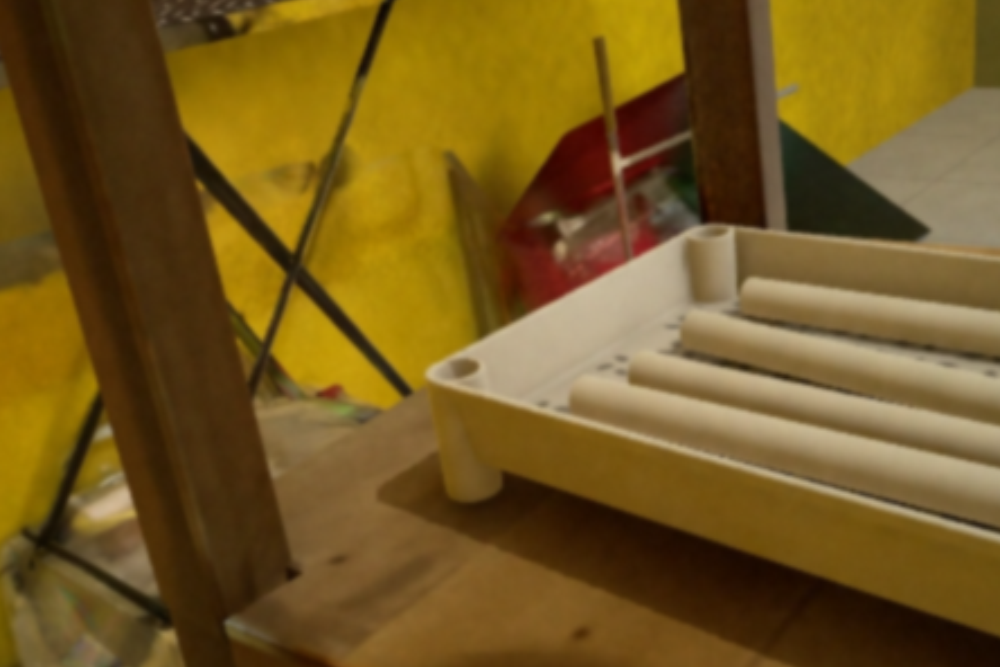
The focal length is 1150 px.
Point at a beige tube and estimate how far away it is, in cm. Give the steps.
Pixel: (942, 485)
Edges: (899, 502), (913, 448)
Apparent span = √((913 − 899)² + (502 − 448)²) = 56 px
True span ≈ 1.7 cm
Depth = focal length × true span ÷ apparent span = 1150 × 1.7 ÷ 56 = 34.9 cm
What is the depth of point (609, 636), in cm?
35.4
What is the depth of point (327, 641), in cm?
37.2
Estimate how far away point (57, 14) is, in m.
0.32
